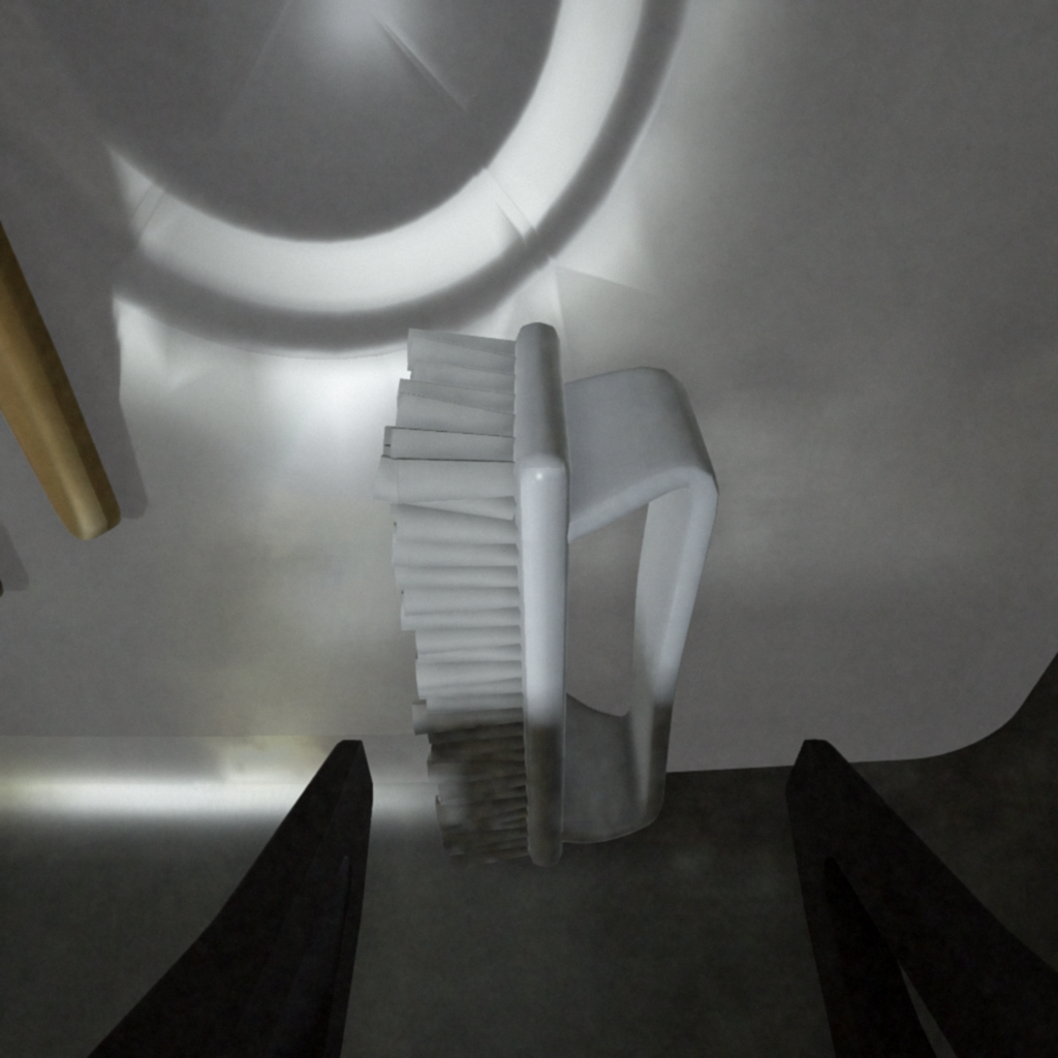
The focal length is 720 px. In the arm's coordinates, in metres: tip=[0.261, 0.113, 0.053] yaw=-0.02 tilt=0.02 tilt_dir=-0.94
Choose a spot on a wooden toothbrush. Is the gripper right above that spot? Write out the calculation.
Wooden toothbrush: at (26, 402)
Spot straight below the gripper: (569, 609)
Error right in the image ≈ -0.074 m
Error up in the image ≈ 0.049 m
Image right, in the arm's axes = (cos(yaw), sin(yaw)) = (cos(-0.02), sin(-0.02)) = (1.000, -0.020)
Image up, in the arm's axes = (-sin(yaw), cos(yaw)) = (0.020, 1.000)
Move = error right × image right + error up × image up = -0.074 × (1.000, -0.020) + 0.049 × (0.020, 1.000) = (-0.073, 0.050) m
Target = tip + move = (0.261, 0.113) + (-0.073, 0.050) = (0.188, 0.163) m
Length of the move = √((-0.073)² + 0.050²) = 0.088 m
Lined up (within 0.02 m)? 0.088 ≥ 0.02, so no
